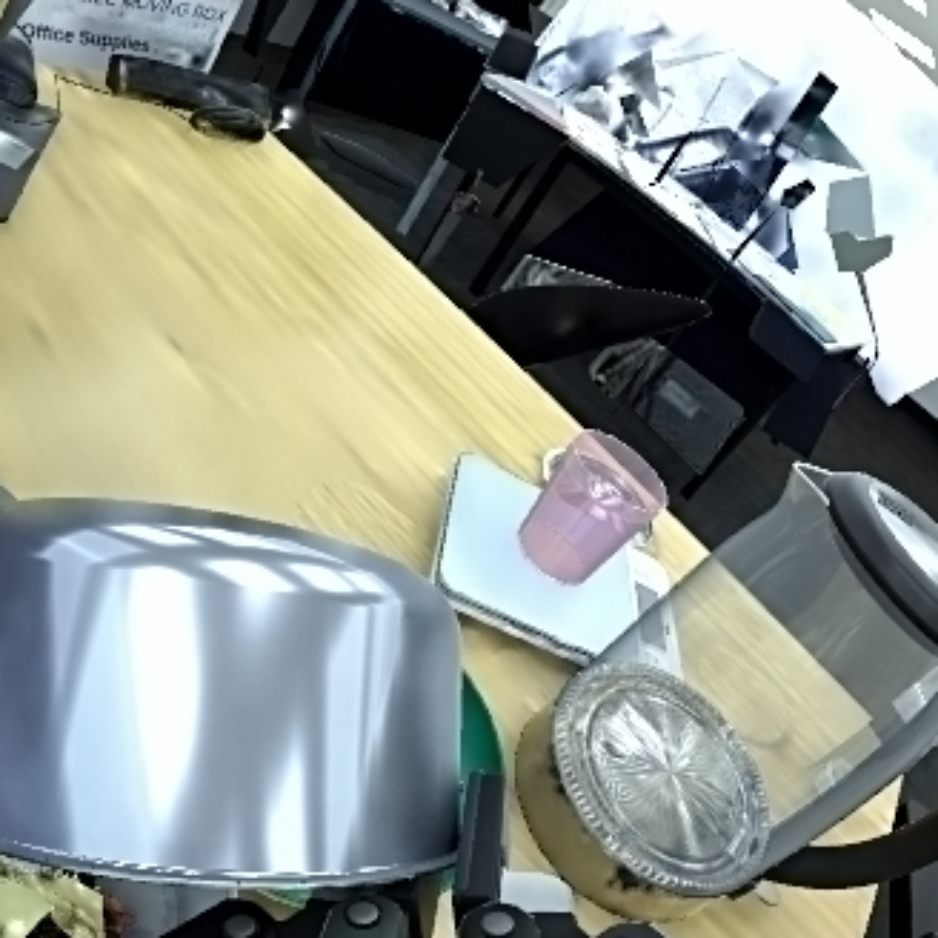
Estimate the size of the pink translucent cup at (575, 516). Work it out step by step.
Real size ≈ 10.6 cm
Edge pixels: (529, 563), (637, 455)
Size in pixels = √((637 − 529)² + (563 − 455)²) = 153 px
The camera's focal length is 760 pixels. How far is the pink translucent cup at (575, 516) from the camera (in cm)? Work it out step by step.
Distance = focal length × real size ÷ size in pixels = 760 × 10.6 ÷ 153 = 52.7 cm
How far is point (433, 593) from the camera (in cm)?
13.4
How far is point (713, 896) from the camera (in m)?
0.354
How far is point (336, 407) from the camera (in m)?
0.561
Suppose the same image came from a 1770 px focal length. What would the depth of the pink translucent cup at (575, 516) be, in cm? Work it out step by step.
Distance = focal length × real size ÷ size in pixels = 1770 × 10.6 ÷ 153 = 122.6 cm
